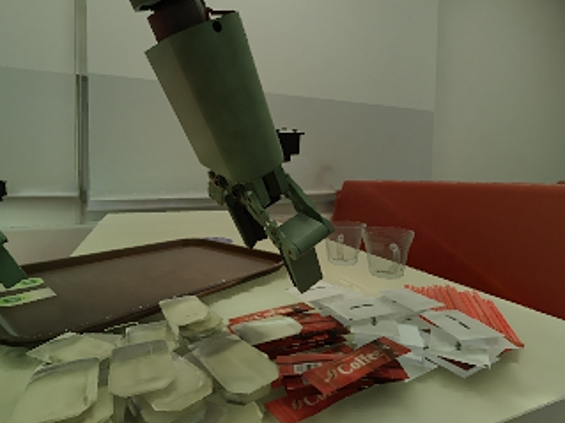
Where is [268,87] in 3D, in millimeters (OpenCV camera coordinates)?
(-76, -644, 1644)

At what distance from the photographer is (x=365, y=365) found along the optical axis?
0.812 ft

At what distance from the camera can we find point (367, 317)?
317 mm

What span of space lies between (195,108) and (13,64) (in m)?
1.569

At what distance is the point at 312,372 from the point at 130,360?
0.125 m

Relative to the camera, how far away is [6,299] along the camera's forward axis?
1.325 feet

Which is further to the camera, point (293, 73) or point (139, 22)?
point (293, 73)

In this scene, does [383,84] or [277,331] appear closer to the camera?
[277,331]

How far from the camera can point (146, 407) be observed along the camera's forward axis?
19.7 cm

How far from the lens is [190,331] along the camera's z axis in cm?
28.0

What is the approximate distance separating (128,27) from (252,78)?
1.533 m

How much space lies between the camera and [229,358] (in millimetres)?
229

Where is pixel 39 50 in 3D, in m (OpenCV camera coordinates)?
(-1.005, -0.670, 1.271)

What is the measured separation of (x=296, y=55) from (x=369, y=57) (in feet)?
1.549

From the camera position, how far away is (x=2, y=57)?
1.225 m

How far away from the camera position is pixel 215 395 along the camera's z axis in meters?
0.246

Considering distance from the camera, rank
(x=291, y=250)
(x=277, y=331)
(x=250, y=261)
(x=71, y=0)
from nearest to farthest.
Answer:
(x=291, y=250) → (x=277, y=331) → (x=250, y=261) → (x=71, y=0)
